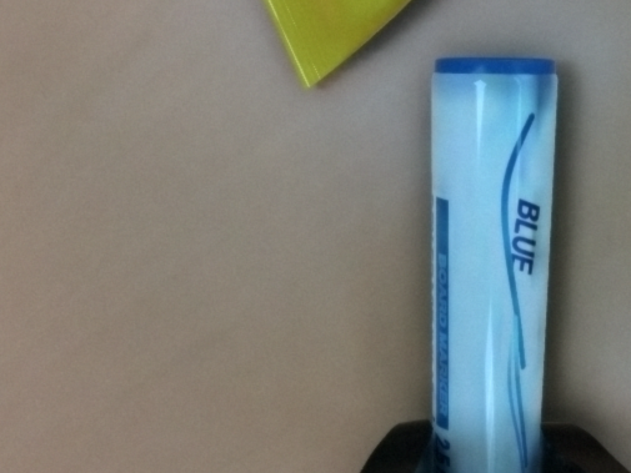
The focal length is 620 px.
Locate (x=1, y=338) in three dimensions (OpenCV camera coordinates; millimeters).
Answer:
(-68, 22, 159)

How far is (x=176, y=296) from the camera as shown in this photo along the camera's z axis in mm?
134

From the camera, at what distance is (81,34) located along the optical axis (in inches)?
5.00

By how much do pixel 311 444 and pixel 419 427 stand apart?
3.4 centimetres

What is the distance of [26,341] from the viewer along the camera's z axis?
0.156 meters

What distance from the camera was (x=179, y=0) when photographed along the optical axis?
4.56 inches

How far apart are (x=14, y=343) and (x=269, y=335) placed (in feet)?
0.215

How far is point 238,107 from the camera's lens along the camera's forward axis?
0.381 ft

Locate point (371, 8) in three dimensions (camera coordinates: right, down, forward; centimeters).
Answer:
(0.9, -3.4, 8.9)

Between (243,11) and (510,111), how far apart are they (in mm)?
55

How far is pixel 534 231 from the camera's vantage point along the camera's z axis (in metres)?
0.083

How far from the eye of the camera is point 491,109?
78 millimetres

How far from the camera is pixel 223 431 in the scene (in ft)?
0.453

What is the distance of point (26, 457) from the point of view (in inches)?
6.55

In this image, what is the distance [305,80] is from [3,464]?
12.6 cm

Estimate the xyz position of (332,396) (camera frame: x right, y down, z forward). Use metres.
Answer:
(0.004, 0.031, 0.124)
